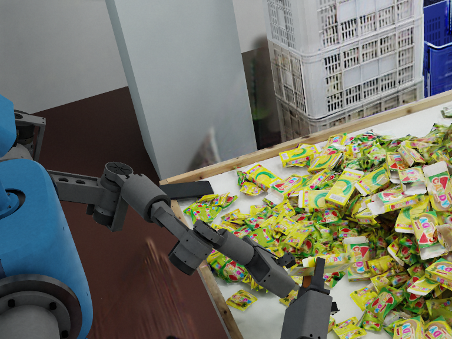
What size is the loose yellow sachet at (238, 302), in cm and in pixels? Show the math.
Real size ≈ 5.2 cm
Edges: (233, 307), (249, 293)
Size in pixels = √((249 - 233)² + (307 - 293)²) = 21 px
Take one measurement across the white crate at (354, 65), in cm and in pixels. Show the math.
Real size ≈ 68.3 cm
Edges: (273, 82), (423, 58)
Size in pixels = √((423 - 273)² + (82 - 58)²) = 152 px
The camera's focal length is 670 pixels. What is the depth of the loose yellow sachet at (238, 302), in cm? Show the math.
Distance from the camera = focal length · real size / size in pixels = 670 · 5.2 / 21 = 165.9 cm
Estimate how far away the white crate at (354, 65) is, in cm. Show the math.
Distance from the camera = focal length · real size / size in pixels = 670 · 68.3 / 152 = 301.1 cm
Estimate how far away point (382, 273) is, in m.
1.533
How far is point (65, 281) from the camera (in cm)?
103.8
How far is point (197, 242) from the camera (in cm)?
132.1
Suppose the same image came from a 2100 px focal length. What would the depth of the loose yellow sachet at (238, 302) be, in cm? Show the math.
Distance from the camera = focal length · real size / size in pixels = 2100 · 5.2 / 21 = 520.0 cm
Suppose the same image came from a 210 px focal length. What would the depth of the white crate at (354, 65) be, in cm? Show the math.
Distance from the camera = focal length · real size / size in pixels = 210 · 68.3 / 152 = 94.4 cm
